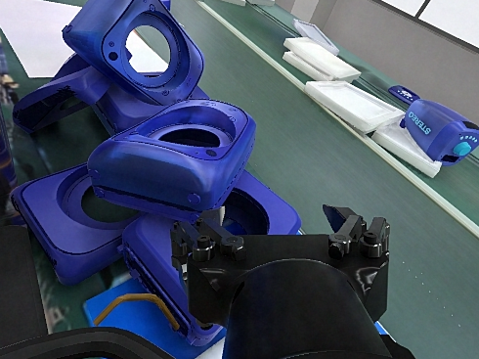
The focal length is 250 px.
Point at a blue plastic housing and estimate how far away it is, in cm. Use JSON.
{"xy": [194, 177], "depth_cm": 27.7}
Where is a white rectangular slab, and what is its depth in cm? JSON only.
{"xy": [355, 107], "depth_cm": 101.4}
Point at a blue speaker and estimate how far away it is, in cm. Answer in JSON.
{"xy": [435, 127], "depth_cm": 91.6}
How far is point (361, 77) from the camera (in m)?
1.489
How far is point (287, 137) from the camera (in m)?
0.781
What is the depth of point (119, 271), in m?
0.347
